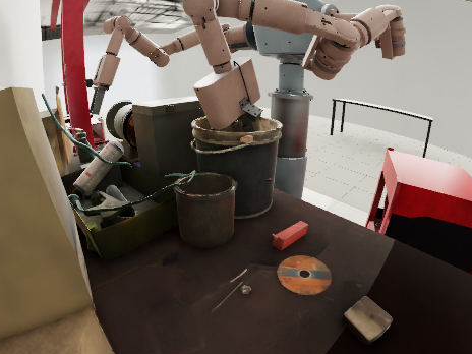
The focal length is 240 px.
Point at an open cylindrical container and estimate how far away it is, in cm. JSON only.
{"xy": [199, 227], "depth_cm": 40.1}
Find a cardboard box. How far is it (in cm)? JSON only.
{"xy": [17, 279], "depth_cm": 19.3}
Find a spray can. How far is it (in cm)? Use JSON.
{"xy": [93, 171], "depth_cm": 56.4}
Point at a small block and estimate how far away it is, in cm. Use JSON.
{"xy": [363, 320], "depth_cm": 23.7}
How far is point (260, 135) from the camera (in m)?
0.432
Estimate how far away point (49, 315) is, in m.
0.229
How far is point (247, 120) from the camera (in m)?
0.521
